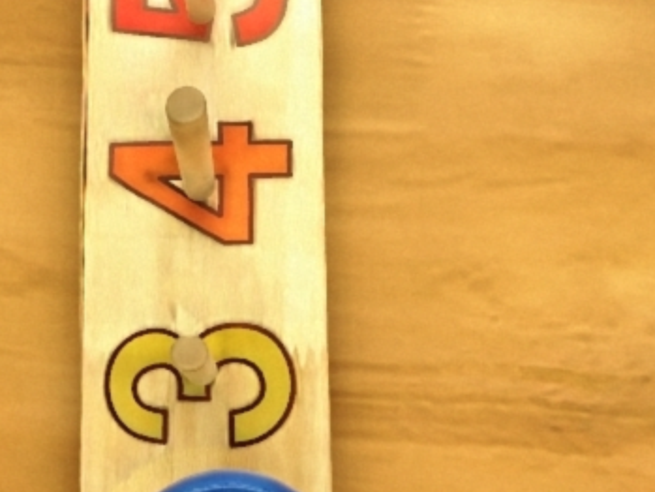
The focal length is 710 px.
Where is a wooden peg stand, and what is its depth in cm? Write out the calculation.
Location: (229, 382)
Edge pixels: (81, 172), (322, 166)
Apparent span = sqrt((322 - 81)^2 + (172 - 166)^2) = 241 px
True span ≈ 5.4 cm
Depth = focal length * true span / apparent span = 710 * 5.4 / 241 = 15.9 cm
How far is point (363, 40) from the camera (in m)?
0.17
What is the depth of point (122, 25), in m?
0.16
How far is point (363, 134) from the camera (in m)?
0.17
